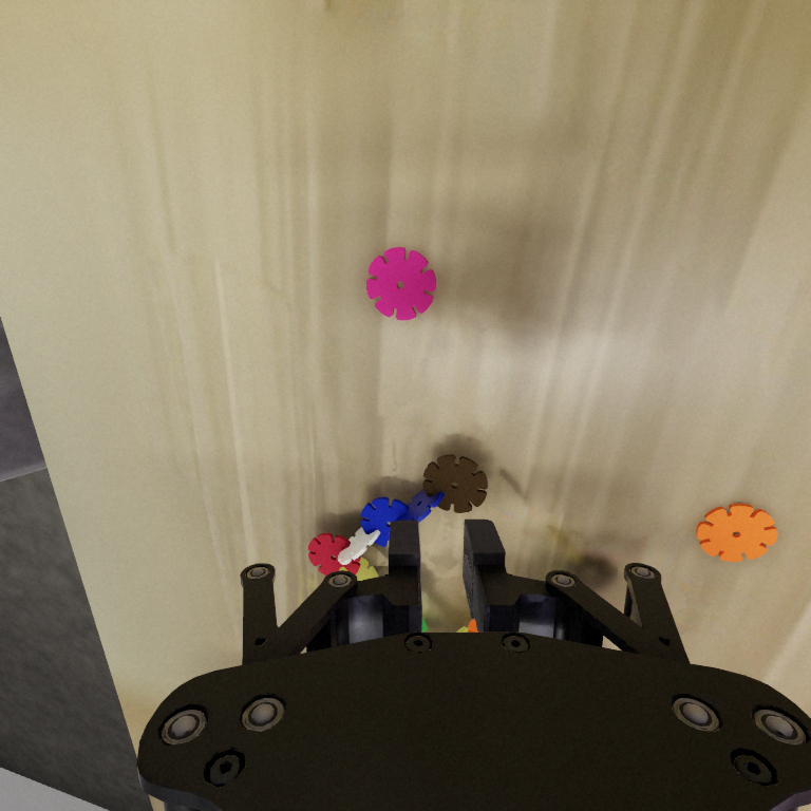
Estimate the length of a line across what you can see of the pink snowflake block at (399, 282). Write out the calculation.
Physical size ≈ 2.6 cm
Edge pixels: (384, 253), (413, 306)
Size in the image = sqrt((413 - 384)^2 + (306 - 253)^2) = 60 px
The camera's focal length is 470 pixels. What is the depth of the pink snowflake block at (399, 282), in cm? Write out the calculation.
Distance = focal length * physical size / size in the image = 470 * 2.6 / 60 = 20.4 cm
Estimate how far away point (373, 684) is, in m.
0.070
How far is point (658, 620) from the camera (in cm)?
9.0
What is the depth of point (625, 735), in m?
0.062
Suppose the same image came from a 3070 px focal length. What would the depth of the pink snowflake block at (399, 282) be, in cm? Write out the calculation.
Distance = focal length * physical size / size in the image = 3070 * 2.6 / 60 = 133.0 cm
